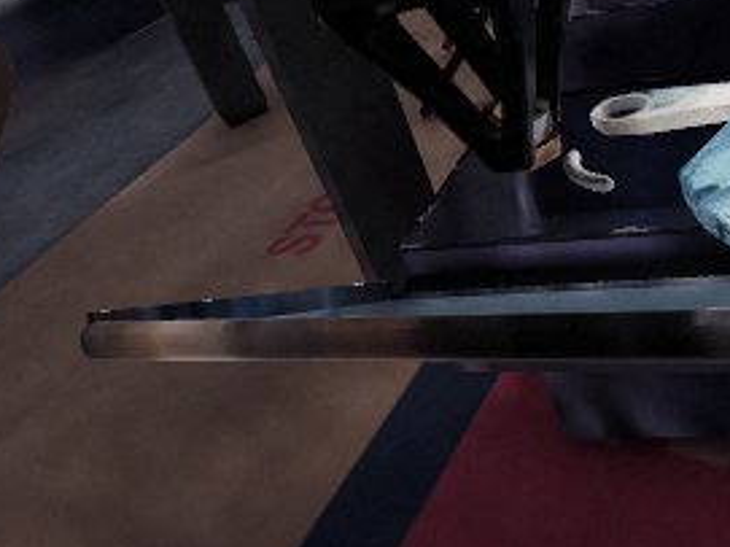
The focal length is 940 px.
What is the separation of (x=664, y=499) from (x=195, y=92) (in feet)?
2.732

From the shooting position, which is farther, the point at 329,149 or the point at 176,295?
the point at 176,295

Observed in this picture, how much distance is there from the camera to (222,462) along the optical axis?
1.585 ft

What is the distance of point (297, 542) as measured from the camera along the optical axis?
1.355ft

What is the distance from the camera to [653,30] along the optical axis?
1.255ft

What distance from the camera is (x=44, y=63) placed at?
1475 millimetres

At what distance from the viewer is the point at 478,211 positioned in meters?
0.345

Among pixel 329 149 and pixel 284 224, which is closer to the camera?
pixel 329 149

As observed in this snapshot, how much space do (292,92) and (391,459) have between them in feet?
0.572

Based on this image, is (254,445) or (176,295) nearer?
(254,445)

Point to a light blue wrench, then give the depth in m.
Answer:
[723,184], 0.246 m

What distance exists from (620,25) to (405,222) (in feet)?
0.481

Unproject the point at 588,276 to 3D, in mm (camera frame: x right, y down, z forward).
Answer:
(65, 1, 269)

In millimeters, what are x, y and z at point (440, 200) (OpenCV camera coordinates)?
(26, -25, 322)

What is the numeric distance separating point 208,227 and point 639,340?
2.042ft

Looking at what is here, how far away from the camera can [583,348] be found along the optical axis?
142 mm

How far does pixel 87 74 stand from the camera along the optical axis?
52.22 inches

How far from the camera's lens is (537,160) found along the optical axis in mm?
298
